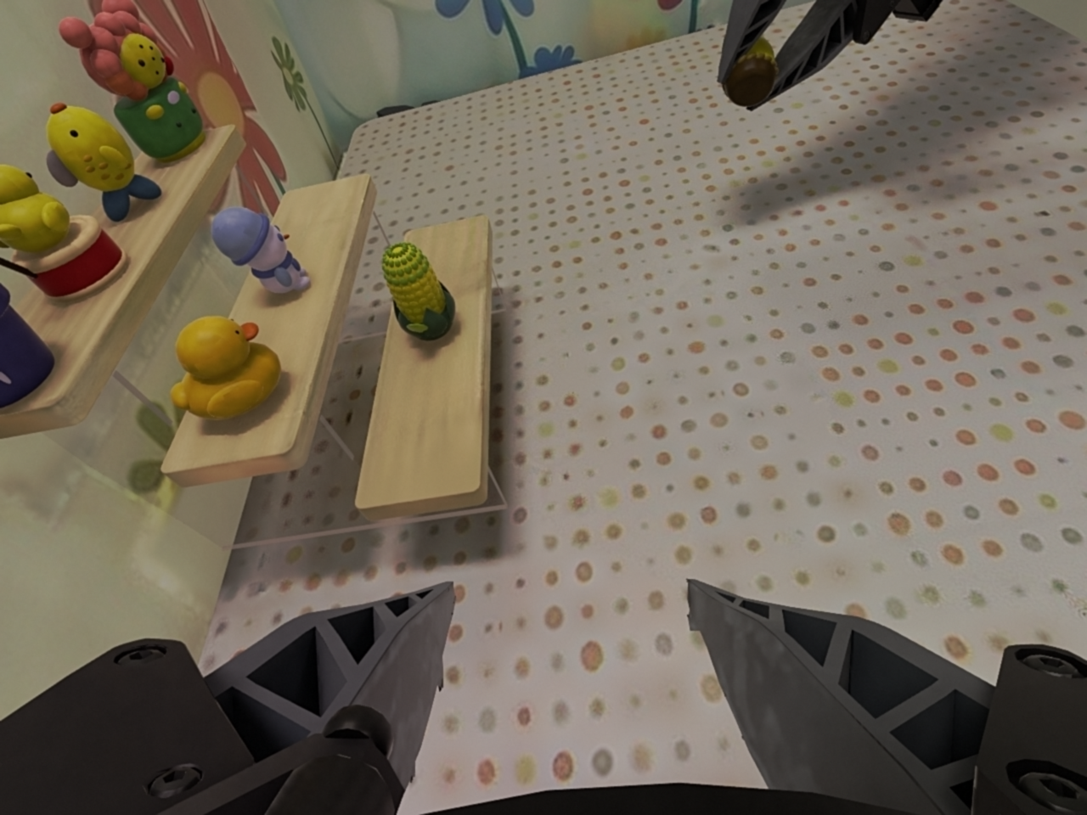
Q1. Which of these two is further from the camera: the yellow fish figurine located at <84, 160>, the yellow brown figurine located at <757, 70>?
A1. The yellow brown figurine

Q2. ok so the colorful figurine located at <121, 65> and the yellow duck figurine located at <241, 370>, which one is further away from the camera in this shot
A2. The colorful figurine

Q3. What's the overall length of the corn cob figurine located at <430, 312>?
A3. 49 mm

